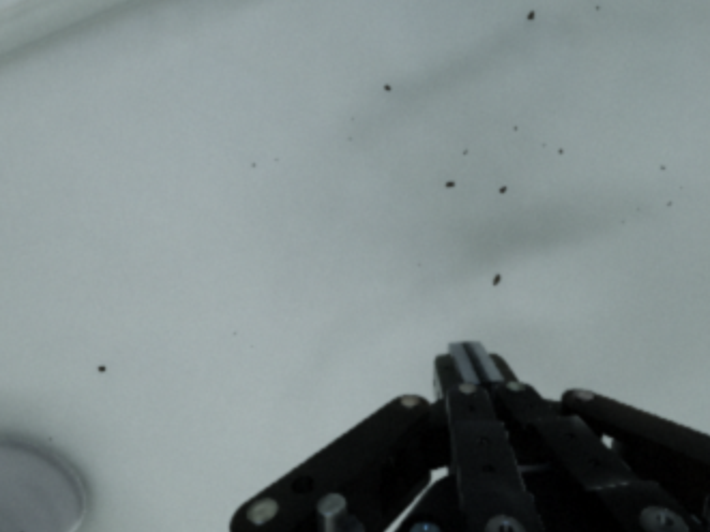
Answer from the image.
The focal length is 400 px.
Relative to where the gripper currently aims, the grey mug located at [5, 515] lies 9.0 inches to the left and 3.6 inches down.
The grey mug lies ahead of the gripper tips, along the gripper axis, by 1.1 inches.
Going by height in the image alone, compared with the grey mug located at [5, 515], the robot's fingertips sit higher.
